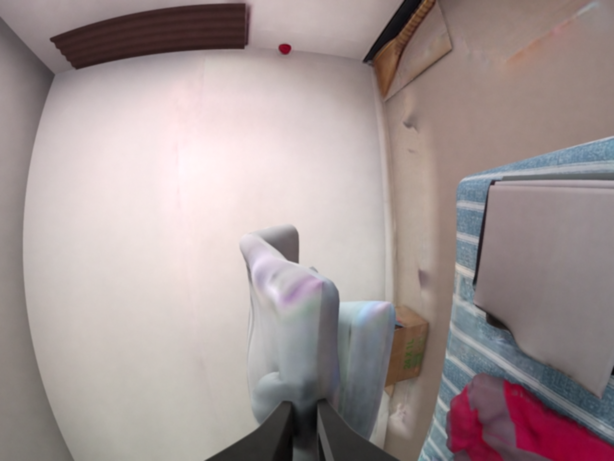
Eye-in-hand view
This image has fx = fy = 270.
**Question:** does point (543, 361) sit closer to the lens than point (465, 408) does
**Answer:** Yes

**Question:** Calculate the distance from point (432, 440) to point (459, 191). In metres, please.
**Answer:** 0.712

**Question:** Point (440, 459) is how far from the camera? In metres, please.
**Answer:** 0.499

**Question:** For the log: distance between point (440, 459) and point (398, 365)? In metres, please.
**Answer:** 0.819

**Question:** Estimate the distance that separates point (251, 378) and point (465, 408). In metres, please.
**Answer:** 0.506

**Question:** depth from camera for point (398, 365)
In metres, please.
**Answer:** 1.301

